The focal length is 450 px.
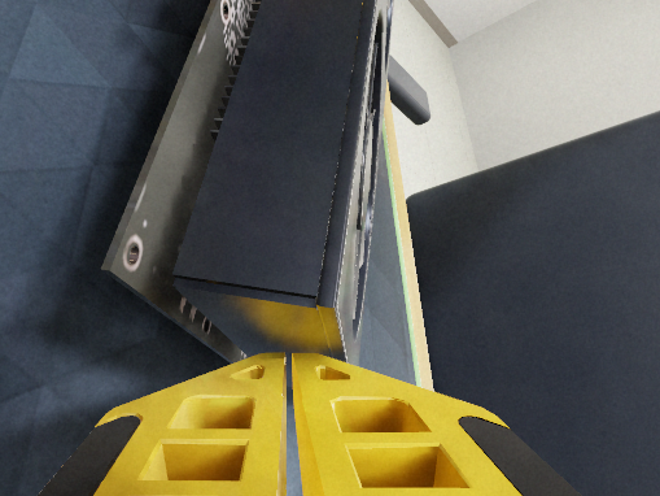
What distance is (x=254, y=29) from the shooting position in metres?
0.088

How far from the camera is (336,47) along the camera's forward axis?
0.084 meters

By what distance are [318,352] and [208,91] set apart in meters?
0.058

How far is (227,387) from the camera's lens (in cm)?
7.4

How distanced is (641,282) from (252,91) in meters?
0.589

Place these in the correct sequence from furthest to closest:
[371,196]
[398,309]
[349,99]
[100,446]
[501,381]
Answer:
[501,381] → [398,309] → [371,196] → [349,99] → [100,446]

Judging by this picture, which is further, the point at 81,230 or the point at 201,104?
the point at 81,230

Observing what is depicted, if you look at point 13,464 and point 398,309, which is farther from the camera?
point 398,309

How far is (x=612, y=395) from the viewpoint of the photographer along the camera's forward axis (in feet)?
1.812

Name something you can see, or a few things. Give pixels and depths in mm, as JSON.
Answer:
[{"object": "graphics card", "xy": [266, 148], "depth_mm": 75}]

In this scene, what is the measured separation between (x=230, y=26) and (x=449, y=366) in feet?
2.012

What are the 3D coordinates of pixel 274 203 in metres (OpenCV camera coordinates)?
(-0.010, -0.007, 0.070)

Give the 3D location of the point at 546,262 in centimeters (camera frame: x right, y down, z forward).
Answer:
(25.0, 1.1, 62.1)

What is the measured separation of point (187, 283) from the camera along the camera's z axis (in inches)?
2.62

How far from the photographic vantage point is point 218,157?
75 mm

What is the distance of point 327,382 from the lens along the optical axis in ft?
0.254

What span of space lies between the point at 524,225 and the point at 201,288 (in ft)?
2.095

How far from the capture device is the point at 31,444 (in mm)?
93
